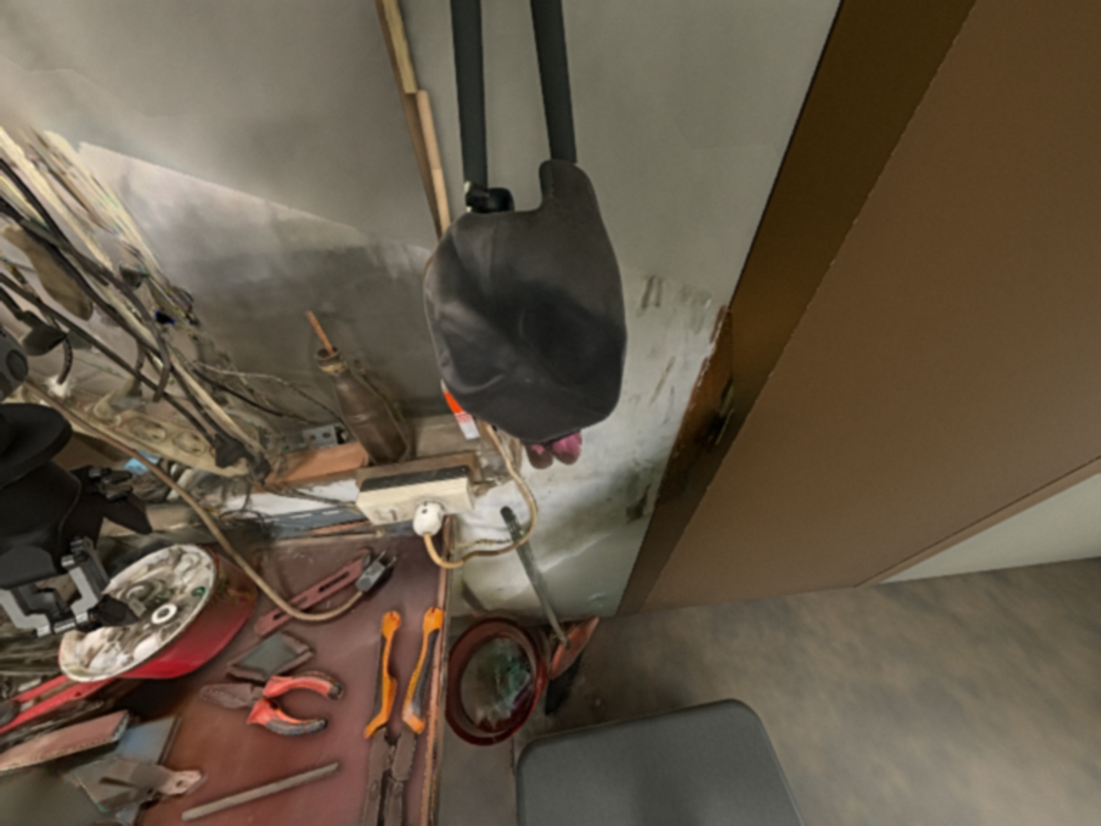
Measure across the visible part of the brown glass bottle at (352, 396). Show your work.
Actual size ≈ 17.7 cm
Opposite edges: (319, 350), (400, 461)
Apparent size = √((400 − 319)² + (461 − 350)²) = 137 px
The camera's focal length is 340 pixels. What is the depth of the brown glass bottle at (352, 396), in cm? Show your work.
Depth = focal length × actual size ÷ apparent size = 340 × 17.7 ÷ 137 = 43.9 cm
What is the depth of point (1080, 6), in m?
0.204
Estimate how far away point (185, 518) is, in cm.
45.2
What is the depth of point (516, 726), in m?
0.796
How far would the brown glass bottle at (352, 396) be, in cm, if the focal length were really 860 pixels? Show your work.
Depth = focal length × actual size ÷ apparent size = 860 × 17.7 ÷ 137 = 111.1 cm
